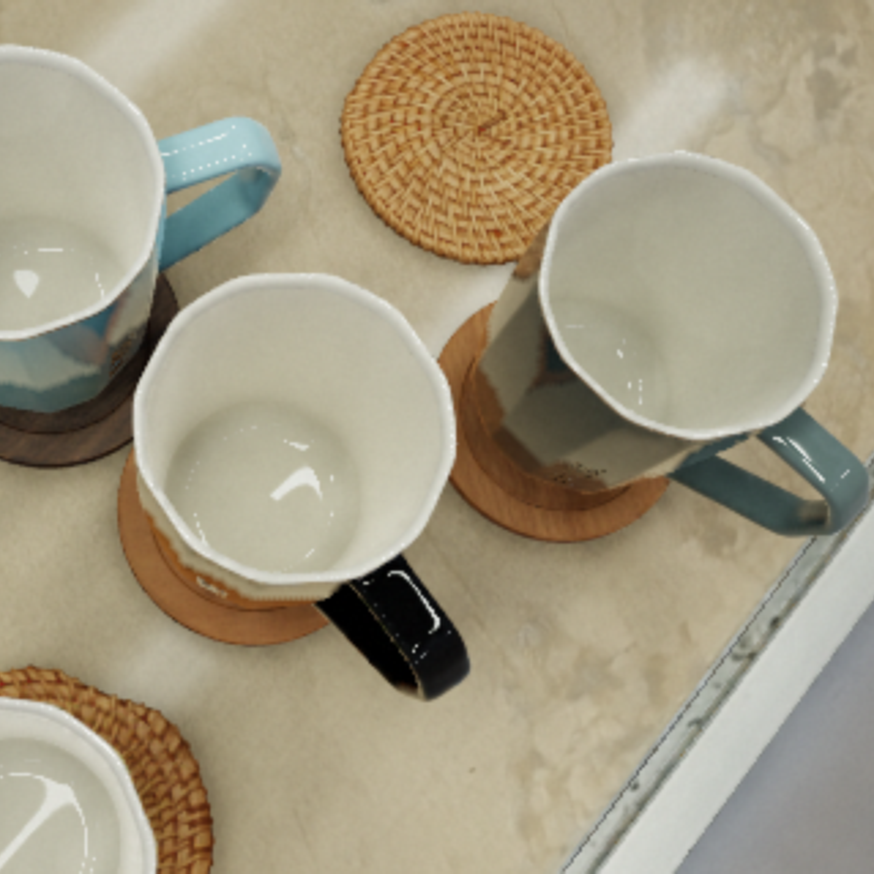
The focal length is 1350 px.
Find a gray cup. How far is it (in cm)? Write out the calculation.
Pixel: (585, 378)
Edge pixels: (500, 293), (827, 363)
Span in pixels = √((827 − 500)² + (363 − 293)²) = 334 px
Actual span ≈ 9.2 cm
Depth = focal length × actual span ÷ span in pixels = 1350 × 9.2 ÷ 334 = 37.2 cm
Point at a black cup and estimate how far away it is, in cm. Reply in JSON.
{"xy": [299, 465], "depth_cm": 45.2}
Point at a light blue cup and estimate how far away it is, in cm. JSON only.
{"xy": [53, 290], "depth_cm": 45.8}
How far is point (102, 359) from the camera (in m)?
0.389
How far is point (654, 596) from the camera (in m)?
0.467
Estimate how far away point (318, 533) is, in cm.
44.7
